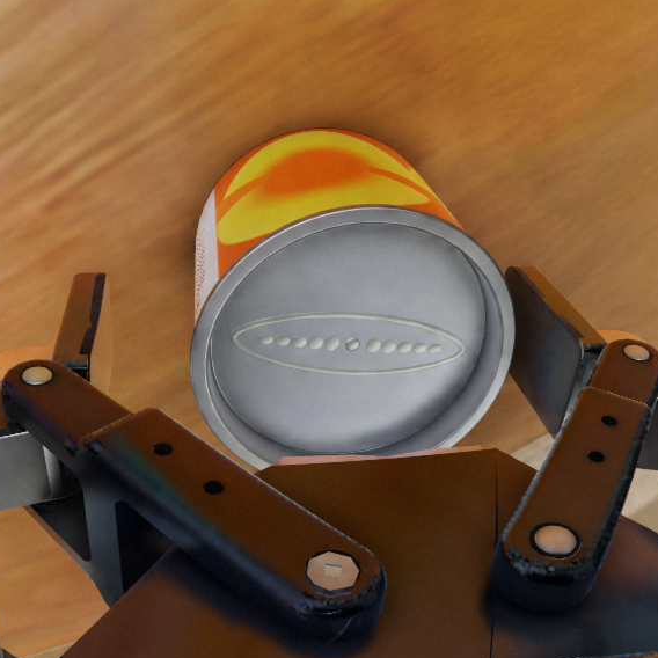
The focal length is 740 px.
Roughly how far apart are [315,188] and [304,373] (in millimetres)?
38

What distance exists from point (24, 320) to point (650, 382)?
0.513ft

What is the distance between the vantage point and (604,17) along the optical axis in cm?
17.4

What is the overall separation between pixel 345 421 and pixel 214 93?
0.270ft

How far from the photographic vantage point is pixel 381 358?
155 mm

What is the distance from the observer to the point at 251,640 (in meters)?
0.072

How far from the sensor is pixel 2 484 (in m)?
0.105

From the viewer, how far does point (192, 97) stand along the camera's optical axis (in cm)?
16.8

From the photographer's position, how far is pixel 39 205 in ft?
0.577

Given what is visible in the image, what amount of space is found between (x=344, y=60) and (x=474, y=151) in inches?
1.67

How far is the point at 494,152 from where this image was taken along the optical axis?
0.618 feet

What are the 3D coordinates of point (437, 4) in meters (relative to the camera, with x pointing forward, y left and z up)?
(0.166, -0.028, 0.077)

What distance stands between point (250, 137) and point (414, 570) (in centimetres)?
12.3

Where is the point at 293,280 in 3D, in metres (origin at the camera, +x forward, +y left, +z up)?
(0.143, 0.007, 0.009)

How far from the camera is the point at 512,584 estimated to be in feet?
0.255

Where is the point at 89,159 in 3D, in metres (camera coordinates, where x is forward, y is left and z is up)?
(0.172, 0.059, 0.041)

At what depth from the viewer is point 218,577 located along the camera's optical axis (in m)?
0.079
